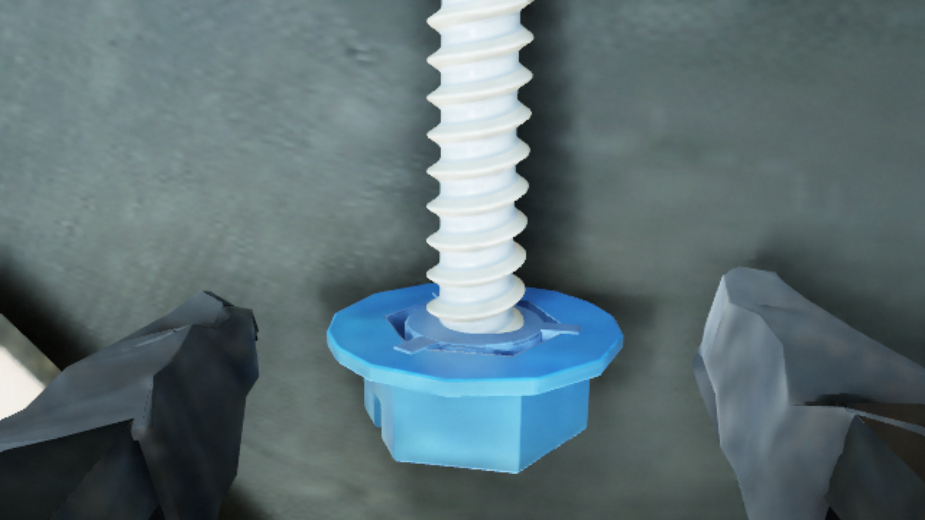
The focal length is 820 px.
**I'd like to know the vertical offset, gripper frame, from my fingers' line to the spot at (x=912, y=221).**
0.5 cm up

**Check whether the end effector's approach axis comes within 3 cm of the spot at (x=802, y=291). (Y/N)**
N

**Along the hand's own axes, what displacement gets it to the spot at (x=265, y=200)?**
2.7 cm to the left, 0.8 cm up, 1.4 cm forward

